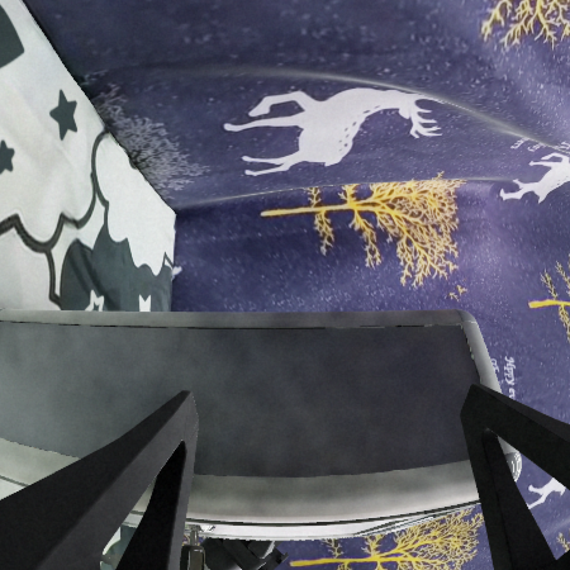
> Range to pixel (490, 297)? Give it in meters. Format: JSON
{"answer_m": 0.573}
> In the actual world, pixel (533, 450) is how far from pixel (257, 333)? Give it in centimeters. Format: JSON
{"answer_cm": 11.7}
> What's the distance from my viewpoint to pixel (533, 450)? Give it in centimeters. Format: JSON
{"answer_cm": 6.1}
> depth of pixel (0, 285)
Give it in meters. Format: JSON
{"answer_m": 0.178}
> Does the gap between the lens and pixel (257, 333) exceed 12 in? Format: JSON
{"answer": false}
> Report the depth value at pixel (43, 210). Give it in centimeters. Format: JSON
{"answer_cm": 22.4}
